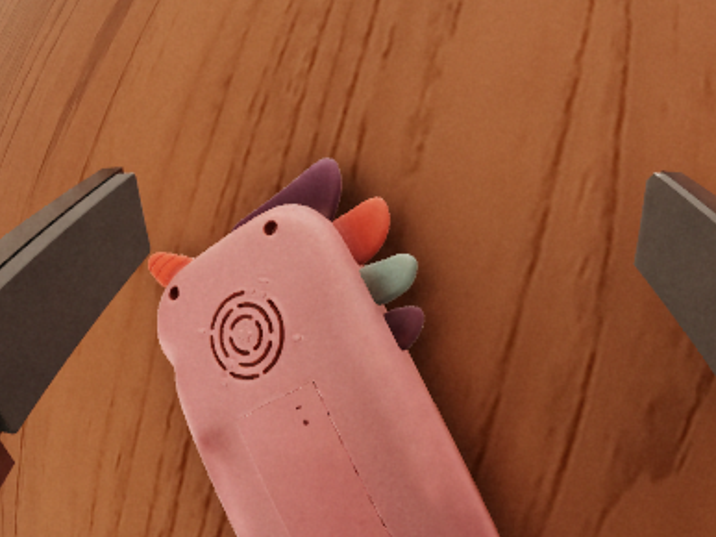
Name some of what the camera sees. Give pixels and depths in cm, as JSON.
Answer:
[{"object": "pink battery cover", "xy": [335, 493], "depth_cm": 11.4}, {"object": "pink toy phone", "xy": [267, 312], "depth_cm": 12.9}]

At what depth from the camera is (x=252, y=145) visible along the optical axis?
0.171m

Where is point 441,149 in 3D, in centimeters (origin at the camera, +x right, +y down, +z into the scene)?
(2.5, -3.6, 14.6)

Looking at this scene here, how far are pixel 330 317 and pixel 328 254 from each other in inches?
0.64

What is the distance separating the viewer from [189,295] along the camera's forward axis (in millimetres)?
139

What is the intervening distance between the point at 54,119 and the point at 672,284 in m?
0.274

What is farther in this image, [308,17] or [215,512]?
[308,17]

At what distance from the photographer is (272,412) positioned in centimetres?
12.3

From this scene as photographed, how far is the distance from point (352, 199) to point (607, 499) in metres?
0.114

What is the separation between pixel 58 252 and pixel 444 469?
0.303ft

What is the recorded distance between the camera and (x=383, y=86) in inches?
6.16

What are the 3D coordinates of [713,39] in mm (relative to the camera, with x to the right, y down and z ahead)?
(112, -73, 119)

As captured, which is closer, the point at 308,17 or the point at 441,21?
the point at 441,21

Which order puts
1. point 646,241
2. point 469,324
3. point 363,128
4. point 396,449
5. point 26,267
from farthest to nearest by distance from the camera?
1. point 363,128
2. point 469,324
3. point 396,449
4. point 646,241
5. point 26,267

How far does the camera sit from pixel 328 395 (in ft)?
0.390

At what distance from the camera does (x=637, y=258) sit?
72mm

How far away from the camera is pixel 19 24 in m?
0.274

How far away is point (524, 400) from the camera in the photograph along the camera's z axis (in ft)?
0.410
